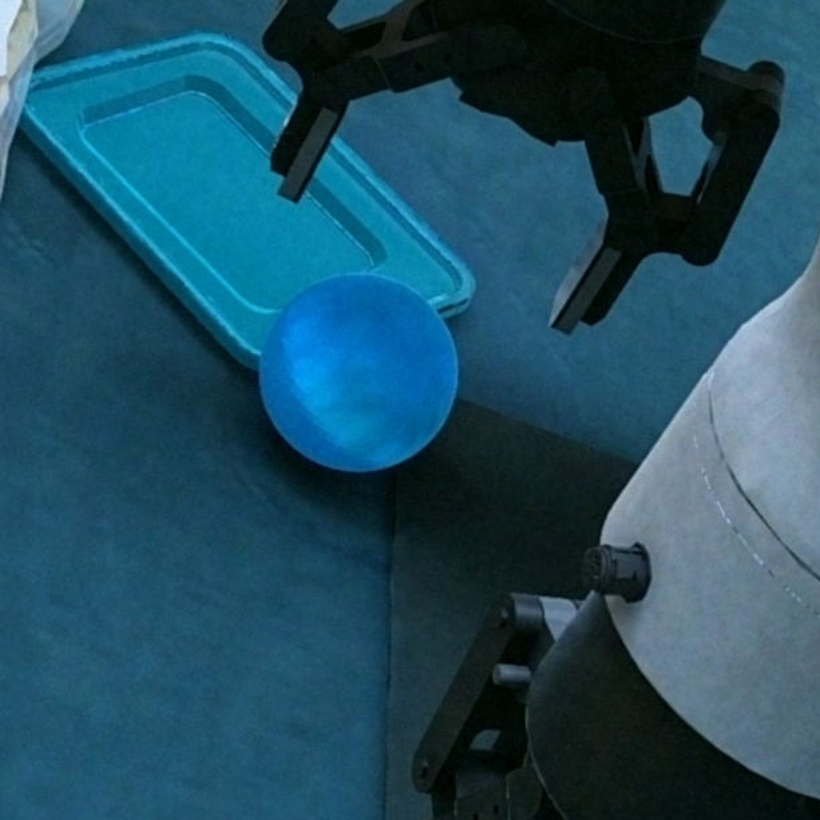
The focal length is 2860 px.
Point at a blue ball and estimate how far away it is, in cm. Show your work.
Position in the image: (364, 408)
Opposite edges: (358, 272), (358, 472)
Size in the image = 472 - 272 = 200 px
Actual size ≈ 6.2 cm
Depth = focal length · actual size / size in the image = 2860 · 6.2 / 200 = 88.7 cm
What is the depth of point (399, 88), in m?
0.821
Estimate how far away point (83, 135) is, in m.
0.978
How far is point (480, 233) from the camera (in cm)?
104.7
